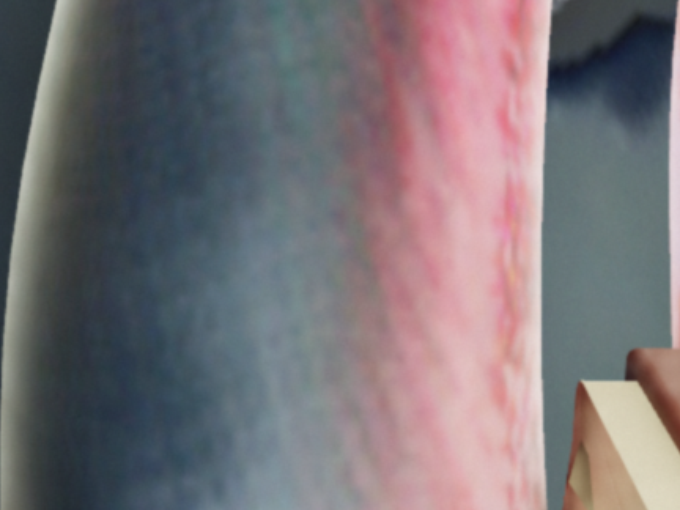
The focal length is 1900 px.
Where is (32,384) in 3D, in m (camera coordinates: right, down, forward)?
(-0.010, 0.004, 0.060)

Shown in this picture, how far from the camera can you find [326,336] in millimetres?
55

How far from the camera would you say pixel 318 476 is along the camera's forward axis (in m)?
0.055

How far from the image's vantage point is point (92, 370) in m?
0.057

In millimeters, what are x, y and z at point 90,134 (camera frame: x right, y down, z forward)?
(-8, -4, 59)

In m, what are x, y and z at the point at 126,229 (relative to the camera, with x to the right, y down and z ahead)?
(-0.006, -0.001, 0.057)

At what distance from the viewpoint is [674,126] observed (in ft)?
0.283

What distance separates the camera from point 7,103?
12.0 cm

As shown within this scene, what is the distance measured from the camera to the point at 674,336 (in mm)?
86

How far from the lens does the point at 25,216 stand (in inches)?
2.43

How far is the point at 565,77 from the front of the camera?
0.483ft

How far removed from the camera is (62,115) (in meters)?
0.060
